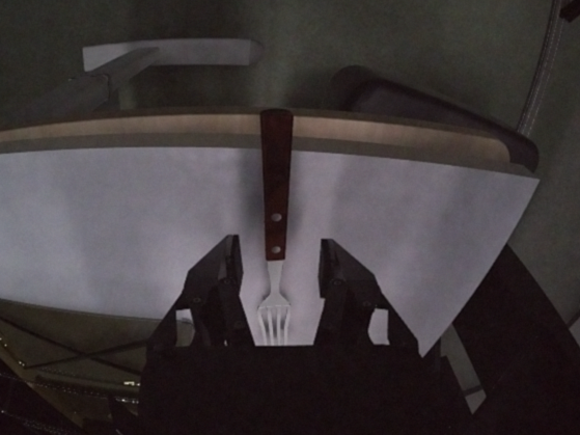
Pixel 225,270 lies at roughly 15.4 cm from the camera.
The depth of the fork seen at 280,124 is 14.9 cm.
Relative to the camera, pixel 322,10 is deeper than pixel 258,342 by 35.6 cm.
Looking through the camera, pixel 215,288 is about 12.4 cm away.
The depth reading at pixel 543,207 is 123.4 cm.
